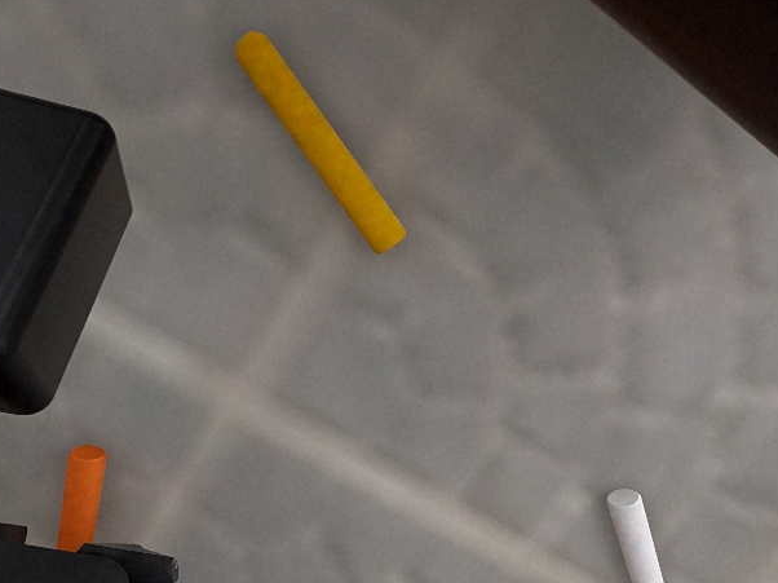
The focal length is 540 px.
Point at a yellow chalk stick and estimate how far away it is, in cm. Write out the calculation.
Location: (305, 120)
Endpoints: (243, 36), (393, 245)
Apparent size = √((393 − 243)² + (245 − 36)²) = 257 px
Actual size ≈ 6.7 cm
Depth = focal length × actual size ÷ apparent size = 540 × 6.7 ÷ 257 = 14.1 cm
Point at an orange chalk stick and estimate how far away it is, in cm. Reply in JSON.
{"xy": [85, 513], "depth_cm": 17.2}
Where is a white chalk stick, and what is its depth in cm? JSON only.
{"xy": [650, 582], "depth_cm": 19.2}
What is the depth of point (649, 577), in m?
0.19
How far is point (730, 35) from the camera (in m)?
0.09
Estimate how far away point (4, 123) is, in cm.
7.3
